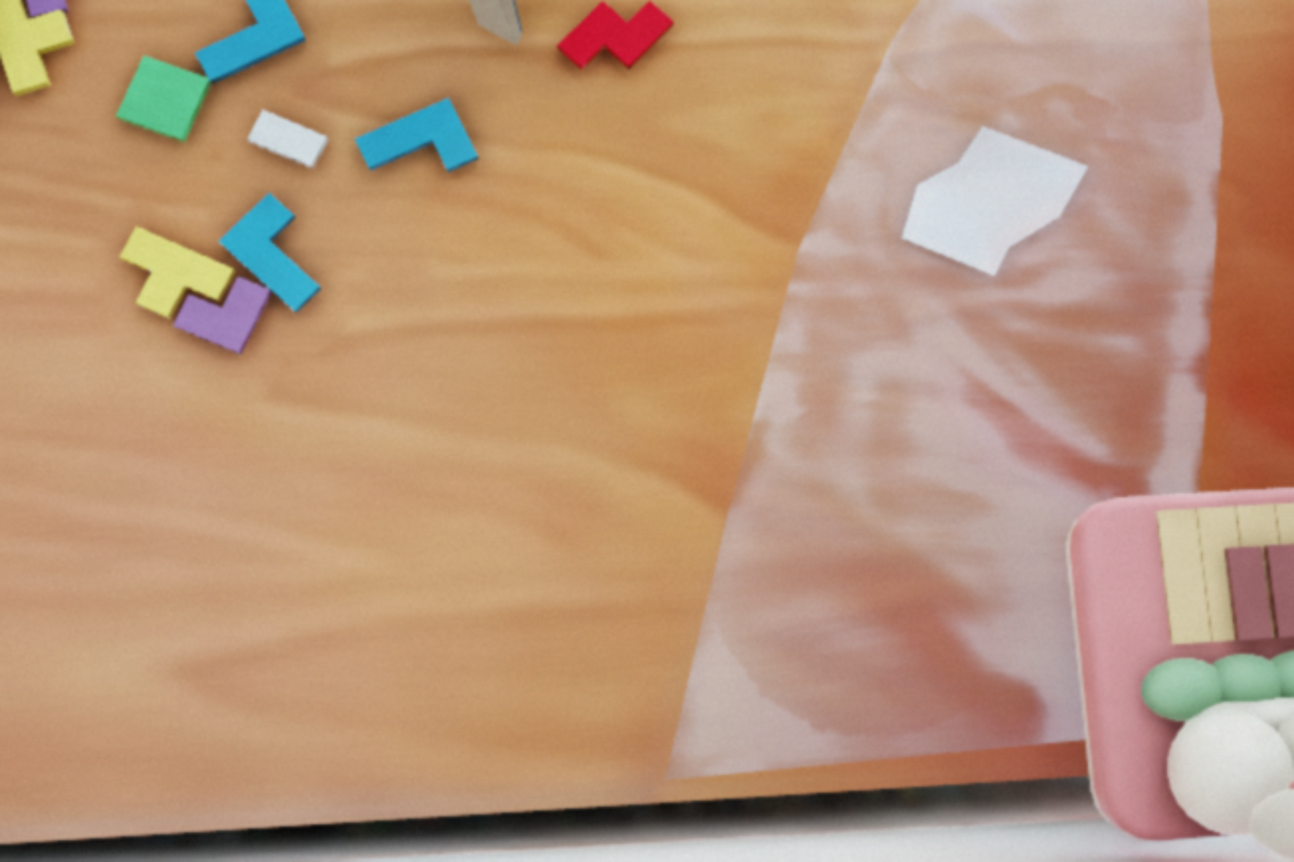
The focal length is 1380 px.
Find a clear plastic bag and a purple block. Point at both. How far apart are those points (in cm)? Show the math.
Clear plastic bag: pixel (1027, 70), depth ≈ 63.0 cm
Purple block: pixel (234, 314), depth ≈ 58.2 cm
Difference in the image plane ≈ 36.3 cm
Depth difference = 63.0 − 58.2 = 4.8 cm
Distance = √(difference in the image plane² + depth difference²) = √(36.3² + 4.8²) = 36.6 cm
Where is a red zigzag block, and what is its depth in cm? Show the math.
Pixel: (611, 32)
Opposite edges: (580, 69), (649, 0)
Apparent span = √((649 − 580)² + (69 − 0)²) = 98 px
Physical span ≈ 4.5 cm
Depth = focal length × physical span ÷ apparent span = 1380 × 4.5 ÷ 98 = 63.4 cm
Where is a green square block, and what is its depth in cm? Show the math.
Pixel: (155, 82)
Opposite edges: (131, 84), (198, 114)
Apparent span = √((198 − 131)² + (114 − 84)²) = 73 px
Physical span ≈ 3.1 cm
Depth = focal length × physical span ÷ apparent span = 1380 × 3.1 ÷ 73 = 58.6 cm
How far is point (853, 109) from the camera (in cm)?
62.8
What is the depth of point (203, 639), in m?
0.563
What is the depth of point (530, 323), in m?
0.598
